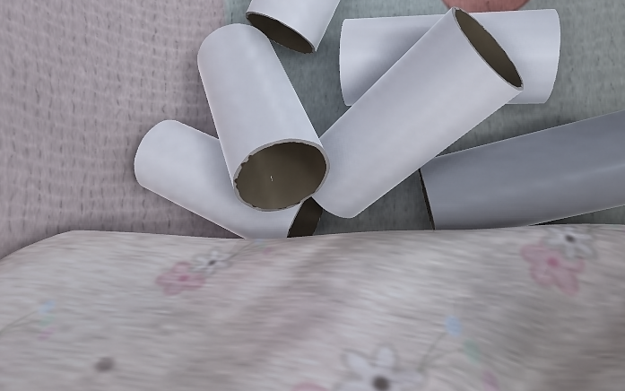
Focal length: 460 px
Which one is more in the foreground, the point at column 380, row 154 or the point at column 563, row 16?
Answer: point at column 380, row 154
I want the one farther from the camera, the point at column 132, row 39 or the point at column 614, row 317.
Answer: point at column 132, row 39
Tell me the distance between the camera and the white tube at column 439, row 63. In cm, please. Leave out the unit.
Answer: 17.1
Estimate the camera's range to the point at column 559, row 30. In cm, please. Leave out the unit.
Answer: 19.7
